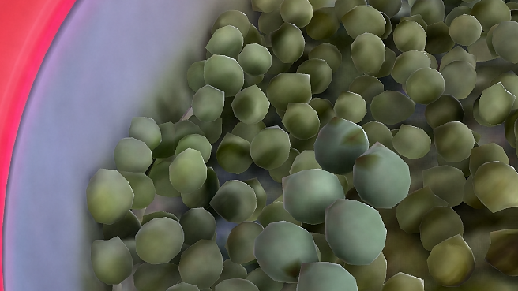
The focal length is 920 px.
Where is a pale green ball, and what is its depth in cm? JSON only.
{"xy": [316, 191], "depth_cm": 21.2}
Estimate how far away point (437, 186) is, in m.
0.233
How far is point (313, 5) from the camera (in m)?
0.315
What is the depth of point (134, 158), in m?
0.258
